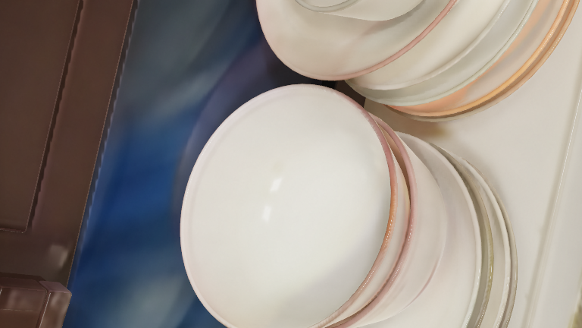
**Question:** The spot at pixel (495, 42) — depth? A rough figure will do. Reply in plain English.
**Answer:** Its depth is about 0.58 meters.

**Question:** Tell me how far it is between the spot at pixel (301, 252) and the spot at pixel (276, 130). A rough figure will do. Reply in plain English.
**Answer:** Just about 0.08 meters.

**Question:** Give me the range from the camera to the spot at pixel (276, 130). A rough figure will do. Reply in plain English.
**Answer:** It's roughly 0.59 meters from the lens.

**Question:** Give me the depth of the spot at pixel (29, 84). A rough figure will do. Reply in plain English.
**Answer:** Close to 0.53 meters.

